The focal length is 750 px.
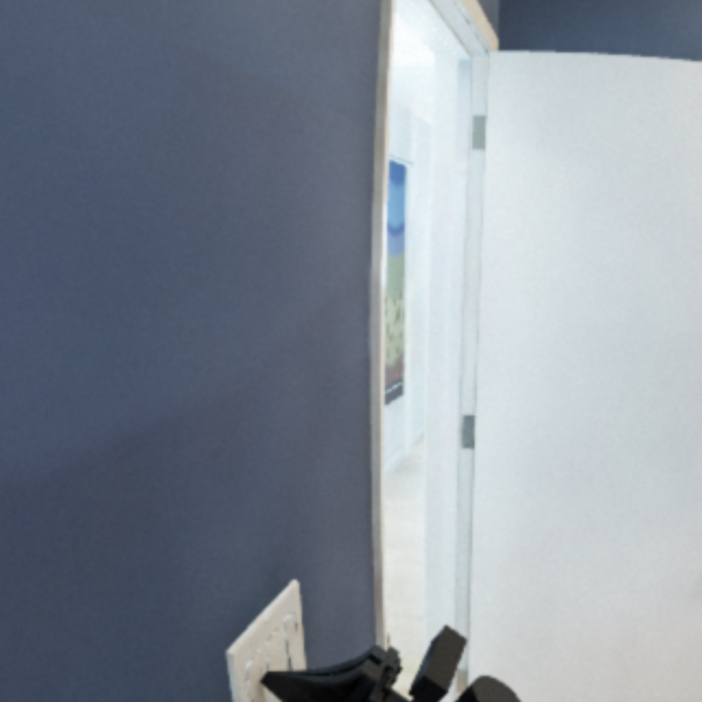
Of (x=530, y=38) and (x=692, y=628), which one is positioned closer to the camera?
(x=692, y=628)

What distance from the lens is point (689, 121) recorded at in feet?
5.15

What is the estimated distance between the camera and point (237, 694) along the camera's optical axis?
2.055 feet

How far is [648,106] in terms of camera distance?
159.7cm

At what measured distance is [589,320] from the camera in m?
1.70

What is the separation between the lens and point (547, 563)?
71.14 inches

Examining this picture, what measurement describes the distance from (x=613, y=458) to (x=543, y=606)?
446 mm

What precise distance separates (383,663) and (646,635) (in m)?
1.41

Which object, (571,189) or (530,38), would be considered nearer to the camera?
(571,189)

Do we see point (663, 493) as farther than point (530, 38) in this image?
No

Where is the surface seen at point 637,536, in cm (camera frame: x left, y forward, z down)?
(-70.6, 172.0, 44.8)

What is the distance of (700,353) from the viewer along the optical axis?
5.319 ft

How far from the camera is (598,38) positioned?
1776mm

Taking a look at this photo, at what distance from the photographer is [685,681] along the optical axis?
5.626 ft

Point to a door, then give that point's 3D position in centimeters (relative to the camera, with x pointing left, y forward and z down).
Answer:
(676, 228), at (-72.4, 160.9, -30.7)

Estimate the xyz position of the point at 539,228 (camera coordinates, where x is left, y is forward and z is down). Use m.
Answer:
(-0.425, 1.717, -0.295)

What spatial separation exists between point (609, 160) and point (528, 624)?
1.20m

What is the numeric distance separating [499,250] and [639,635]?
3.442ft

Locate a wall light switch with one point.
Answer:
[248, 646]
